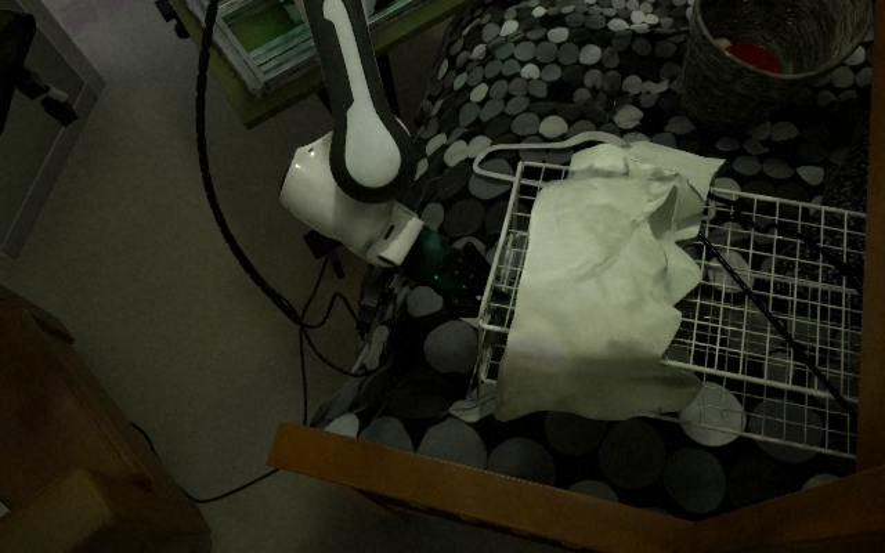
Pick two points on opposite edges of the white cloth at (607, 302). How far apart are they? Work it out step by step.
Actual span ≈ 36.9 cm
Opposite edges: (596, 420), (623, 145)
Span in pixels = √((623 − 596)² + (420 − 145)²) = 276 px
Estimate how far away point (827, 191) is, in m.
1.24
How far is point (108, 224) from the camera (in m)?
2.30
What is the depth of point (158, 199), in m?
2.32
